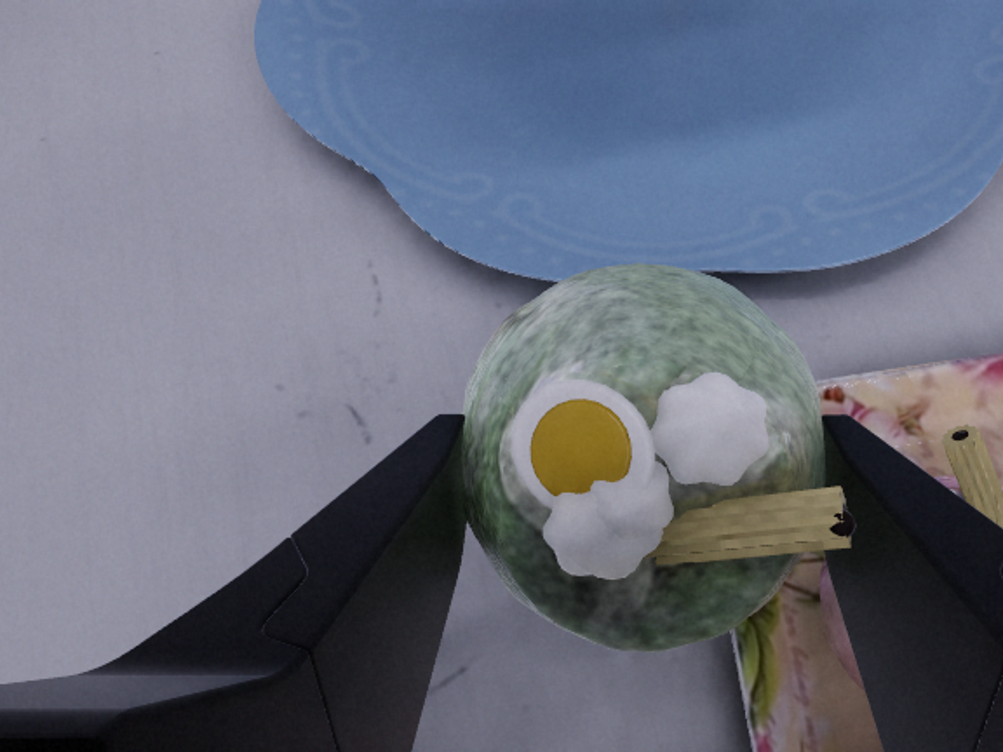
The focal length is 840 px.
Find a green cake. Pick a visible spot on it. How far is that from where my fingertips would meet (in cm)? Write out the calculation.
Where the fingertips would meet: pixel (633, 445), depth: about 12.2 cm
Green cake: pixel (655, 422), depth: about 9.3 cm
Forward = object depth - fingertip depth = 9.3 - 12.2 = -2.9 cm
Right of the fingertips: about 0.2 cm
Down from the fingertips: about -0.5 cm
Straight-line distance = sqrt(forward^2 + right^2 + down^2) = sqrt((-2.9)^2 + 0.2^2 + (-0.5)^2) = 2.9 cm
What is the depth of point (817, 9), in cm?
26.5
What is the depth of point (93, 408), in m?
0.228
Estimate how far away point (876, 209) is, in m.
0.218
